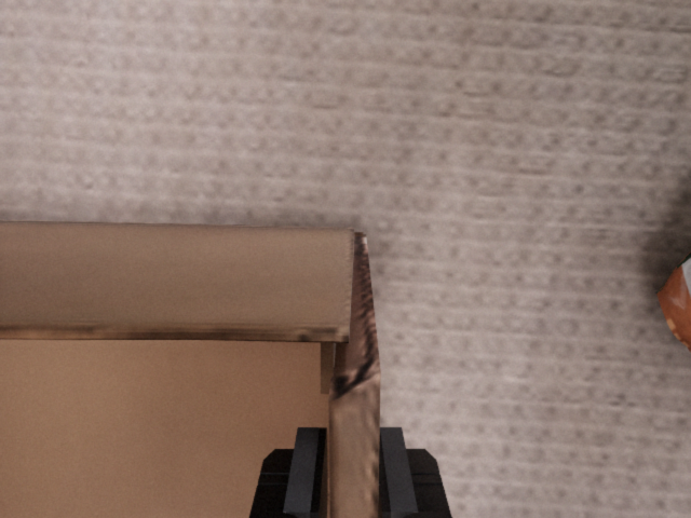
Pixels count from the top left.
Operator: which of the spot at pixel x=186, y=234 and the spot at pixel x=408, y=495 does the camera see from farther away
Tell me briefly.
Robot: The spot at pixel x=186, y=234 is further.
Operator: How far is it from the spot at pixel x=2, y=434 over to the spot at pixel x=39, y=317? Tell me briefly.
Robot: Close to 14.2 centimeters.
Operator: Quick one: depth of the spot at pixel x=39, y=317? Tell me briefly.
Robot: 13.9 centimeters.
